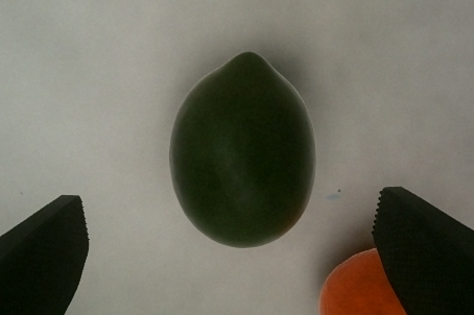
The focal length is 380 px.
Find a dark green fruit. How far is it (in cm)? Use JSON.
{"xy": [237, 120], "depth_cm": 12.2}
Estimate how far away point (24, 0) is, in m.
0.16
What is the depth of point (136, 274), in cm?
21.9
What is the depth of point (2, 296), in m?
0.08
